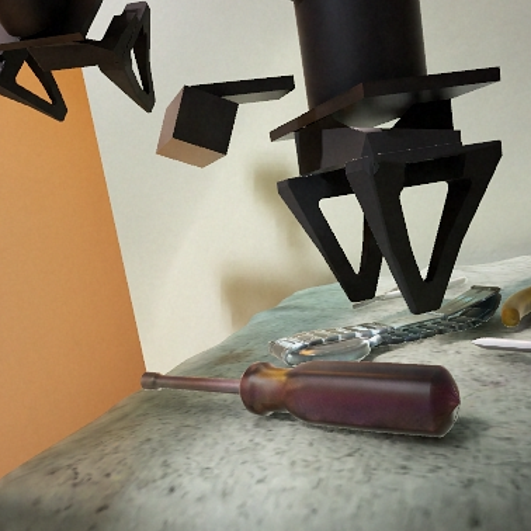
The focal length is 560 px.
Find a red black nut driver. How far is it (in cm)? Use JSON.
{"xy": [337, 401], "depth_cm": 17.7}
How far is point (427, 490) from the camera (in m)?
0.139
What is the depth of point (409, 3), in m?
0.247
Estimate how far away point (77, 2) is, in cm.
40.0
